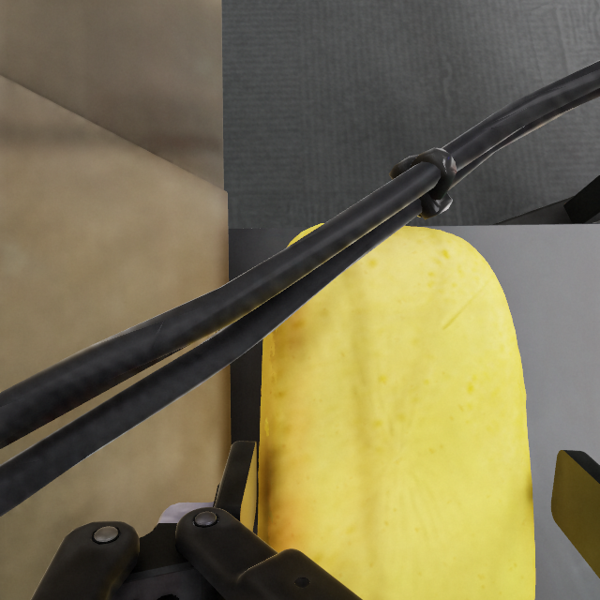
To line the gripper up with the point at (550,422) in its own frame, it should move 7.7cm right and 1.4cm down.
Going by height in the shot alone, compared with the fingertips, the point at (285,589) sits lower.
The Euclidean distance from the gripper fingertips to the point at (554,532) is 10.2cm.
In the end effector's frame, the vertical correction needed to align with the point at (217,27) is 15.4cm up.
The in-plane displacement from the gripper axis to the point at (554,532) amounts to 7.4cm right and 5.5cm down.
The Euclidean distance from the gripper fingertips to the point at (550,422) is 10.0cm.
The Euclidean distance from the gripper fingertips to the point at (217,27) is 18.9cm.
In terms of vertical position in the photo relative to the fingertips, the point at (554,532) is further down.
